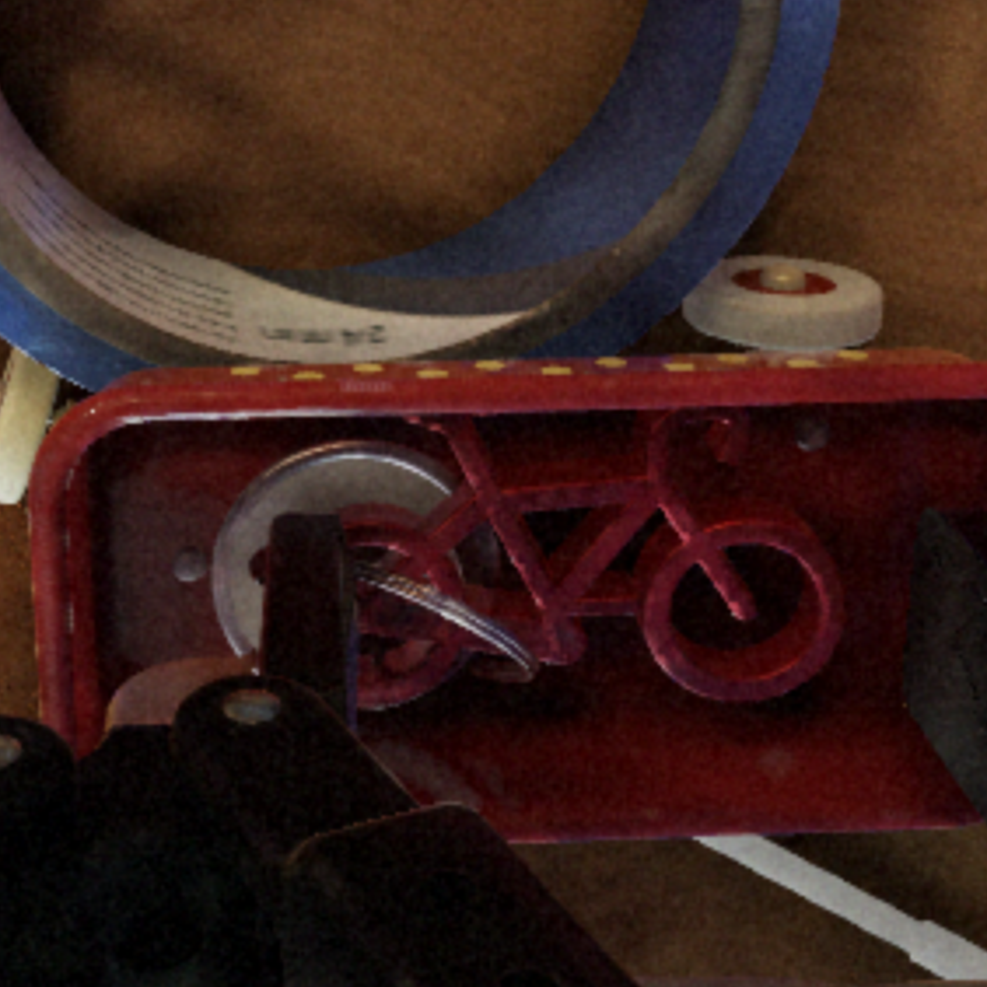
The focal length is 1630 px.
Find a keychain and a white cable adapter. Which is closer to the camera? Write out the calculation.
Keychain: pixel (446, 607), depth ≈ 15.5 cm
White cable adapter: pixel (974, 960), depth ≈ 20.1 cm
Comparison: 15.5 < 20.1
Closer: keychain
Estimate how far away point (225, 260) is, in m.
0.19
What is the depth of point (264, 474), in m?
0.17
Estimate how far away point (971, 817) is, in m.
0.16
